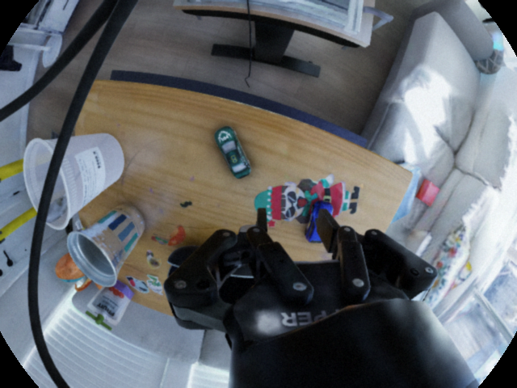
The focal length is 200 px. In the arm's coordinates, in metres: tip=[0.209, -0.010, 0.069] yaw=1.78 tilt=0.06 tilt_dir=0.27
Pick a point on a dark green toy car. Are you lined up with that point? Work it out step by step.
Dark green toy car: pixel (229, 145)
Spot straight below the gripper: (278, 177)
Offset right in the picture ≈ -0.067 m
Offset up in the picture ≈ 0.047 m
Picture right, in the arm's axes = (cos(yaw), sin(yaw)) = (cos(1.78), sin(1.78)) = (-0.208, 0.978)
Picture up, in the arm's axes = (-sin(yaw), cos(yaw)) = (-0.978, -0.208)
Move = offset right * picture right + offset up * picture up = -0.067 * (-0.208, 0.978) + 0.047 * (-0.978, -0.208) = (-0.032, -0.075) m
Target = tip + move = (0.209, -0.010) + (-0.032, -0.075) = (0.177, -0.085) m
Distance to move = sqrt((-0.032)^2 + (-0.075)^2) = 0.082 m
Lined up (within 0.02 m)? 0.082 >= 0.02, so no
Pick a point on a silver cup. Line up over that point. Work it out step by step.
Silver cup: pixel (103, 247)
Spot straight below the gripper: (278, 177)
Offset right in the picture ≈ -0.221 m
Offset up in the picture ≈ -0.056 m
Picture right, in the arm's axes = (cos(yaw), sin(yaw)) = (cos(1.78), sin(1.78)) = (-0.208, 0.978)
Picture up, in the arm's axes = (-sin(yaw), cos(yaw)) = (-0.978, -0.208)
Move = offset right * picture right + offset up * picture up = -0.221 * (-0.208, 0.978) + (-0.056) * (-0.978, -0.208) = (0.101, -0.204) m
Target = tip + move = (0.209, -0.010) + (0.101, -0.204) = (0.310, -0.214) m
Distance to move = sqrt(0.101^2 + (-0.204)^2) = 0.228 m
Lined up before the move (within 0.02 m)? 0.228 >= 0.02, so no
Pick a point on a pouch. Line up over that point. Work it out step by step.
Pouch: pixel (111, 301)
Spot straight below the gripper: (278, 177)
Offset right in the picture ≈ -0.350 m
Offset up in the picture ≈ -0.265 m
Picture right, in the arm's axes = (cos(yaw), sin(yaw)) = (cos(1.78), sin(1.78)) = (-0.208, 0.978)
Picture up, in the arm's axes = (-sin(yaw), cos(yaw)) = (-0.978, -0.208)
Move = offset right * picture right + offset up * picture up = -0.350 * (-0.208, 0.978) + (-0.265) * (-0.978, -0.208) = (0.332, -0.287) m
Target = tip + move = (0.209, -0.010) + (0.332, -0.287) = (0.541, -0.297) m
Distance to move = sqrt(0.332^2 + (-0.287)^2) = 0.439 m
Lined up before the move (within 0.02 m)? 0.439 >= 0.02, so no
